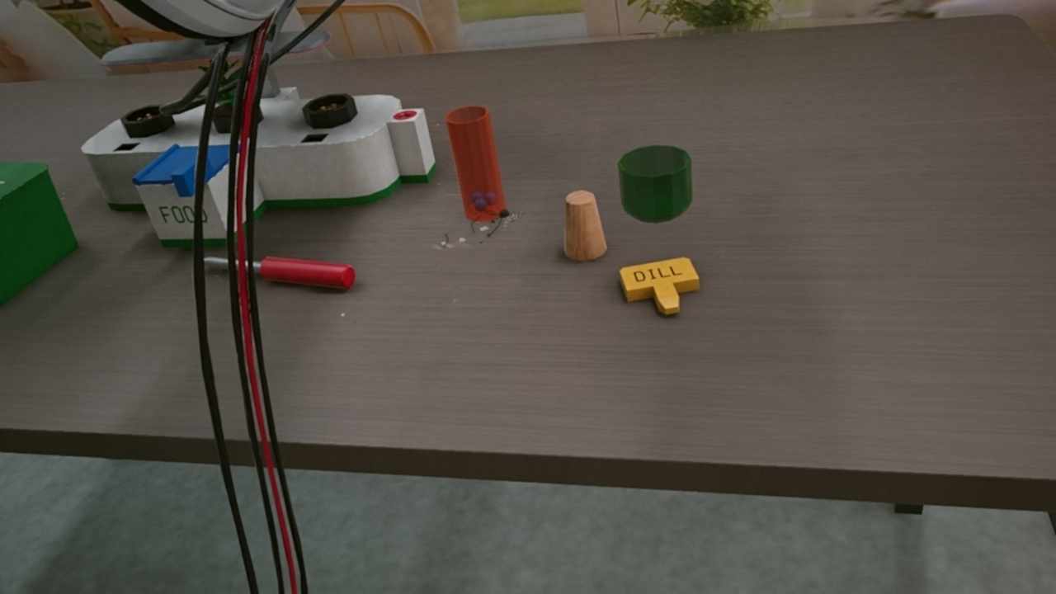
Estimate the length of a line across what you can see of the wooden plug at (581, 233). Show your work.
Physical size: about 5.4 cm
Edge pixels: (572, 193), (588, 260)
Size in the image = sqrt((588 - 572)^2 + (260 - 193)^2) = 69 px
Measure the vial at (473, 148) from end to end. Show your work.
Physical size: about 9.8 cm
Edge pixels: (465, 106), (488, 220)
Size in the image = sqrt((488 - 465)^2 + (220 - 106)^2) = 116 px
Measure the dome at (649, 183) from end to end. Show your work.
Physical size: about 5.8 cm
Edge pixels: (619, 185), (692, 182)
Size in the image = sqrt((692 - 619)^2 + (185 - 182)^2) = 73 px
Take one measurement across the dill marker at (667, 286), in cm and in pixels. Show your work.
Physical size: about 5.3 cm
Edge pixels: (625, 294), (698, 281)
Size in the image = sqrt((698 - 625)^2 + (294 - 281)^2) = 74 px
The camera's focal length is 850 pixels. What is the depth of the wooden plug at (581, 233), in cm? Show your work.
Depth = focal length * physical size / size in the image = 850 * 5.4 / 69 = 66.5 cm
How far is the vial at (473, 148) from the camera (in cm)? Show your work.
Depth = focal length * physical size / size in the image = 850 * 9.8 / 116 = 71.8 cm
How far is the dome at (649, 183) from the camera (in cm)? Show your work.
Depth = focal length * physical size / size in the image = 850 * 5.8 / 73 = 67.5 cm
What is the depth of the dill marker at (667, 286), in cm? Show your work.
Depth = focal length * physical size / size in the image = 850 * 5.3 / 74 = 60.9 cm
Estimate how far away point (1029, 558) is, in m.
1.23
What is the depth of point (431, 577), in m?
1.35
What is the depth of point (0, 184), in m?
0.74
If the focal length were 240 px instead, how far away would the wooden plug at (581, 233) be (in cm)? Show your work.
Depth = focal length * physical size / size in the image = 240 * 5.4 / 69 = 18.8 cm
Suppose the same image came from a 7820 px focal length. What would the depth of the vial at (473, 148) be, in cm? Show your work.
Depth = focal length * physical size / size in the image = 7820 * 9.8 / 116 = 660.7 cm
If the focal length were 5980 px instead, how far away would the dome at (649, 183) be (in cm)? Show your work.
Depth = focal length * physical size / size in the image = 5980 * 5.8 / 73 = 475.1 cm
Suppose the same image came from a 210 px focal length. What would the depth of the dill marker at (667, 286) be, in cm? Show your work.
Depth = focal length * physical size / size in the image = 210 * 5.3 / 74 = 15.0 cm
